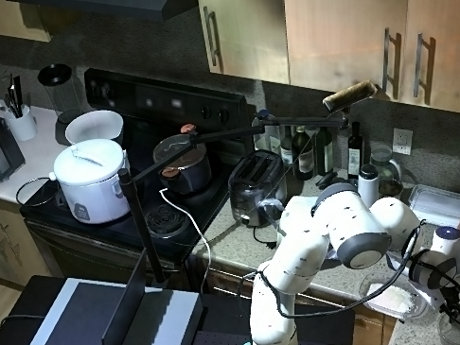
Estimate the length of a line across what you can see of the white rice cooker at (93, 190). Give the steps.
True size ≈ 32.3 cm
Opposite edges: (83, 140), (100, 223)
Size in pixels = √((100 - 83)² + (223 - 140)²) = 85 px
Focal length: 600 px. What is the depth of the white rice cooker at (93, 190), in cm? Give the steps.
Distance from the camera = focal length × true size / size in pixels = 600 × 32.3 / 85 = 228.0 cm
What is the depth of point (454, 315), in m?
1.776
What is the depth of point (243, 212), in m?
2.247
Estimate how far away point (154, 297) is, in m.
1.985
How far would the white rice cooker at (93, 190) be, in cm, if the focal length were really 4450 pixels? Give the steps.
Distance from the camera = focal length × true size / size in pixels = 4450 × 32.3 / 85 = 1691.0 cm
